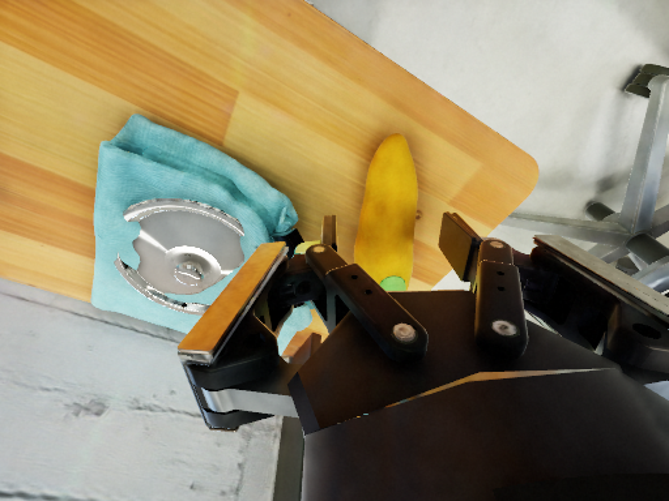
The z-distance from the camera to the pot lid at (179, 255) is 188 millimeters.
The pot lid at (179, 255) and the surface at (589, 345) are 204 millimeters apart.
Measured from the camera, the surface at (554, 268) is 112 millimeters away.
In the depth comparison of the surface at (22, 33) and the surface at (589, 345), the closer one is the surface at (589, 345).
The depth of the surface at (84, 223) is 192 millimeters.
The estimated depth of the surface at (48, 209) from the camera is 185 millimeters.
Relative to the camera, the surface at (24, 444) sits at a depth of 171 millimeters.
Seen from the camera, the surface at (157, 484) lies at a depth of 186 millimeters.
